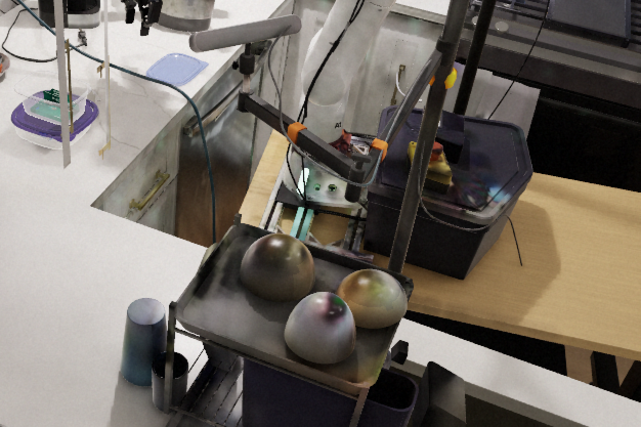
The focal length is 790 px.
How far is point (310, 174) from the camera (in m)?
1.894
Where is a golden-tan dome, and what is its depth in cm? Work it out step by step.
Location: (367, 298)
Edges: (355, 271), (391, 324)
Apparent size = sqrt((391 - 355)^2 + (324 - 271)^2) = 64 px
True size ≈ 9.1 cm
Depth = focal length * true size / apparent size = 790 * 9.1 / 64 = 112.3 cm
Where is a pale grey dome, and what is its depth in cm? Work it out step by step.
Location: (329, 339)
Edges: (320, 291), (320, 363)
Apparent size = 363 - 291 = 72 px
True size ≈ 9.2 cm
Depth = focal length * true size / apparent size = 790 * 9.2 / 72 = 100.9 cm
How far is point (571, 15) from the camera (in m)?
2.492
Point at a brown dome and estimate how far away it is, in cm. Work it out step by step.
Location: (286, 269)
Edges: (240, 267), (315, 267)
Apparent size = 315 - 240 = 75 px
True size ≈ 10.7 cm
Depth = focal length * true size / apparent size = 790 * 10.7 / 75 = 112.7 cm
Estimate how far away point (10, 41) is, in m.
2.087
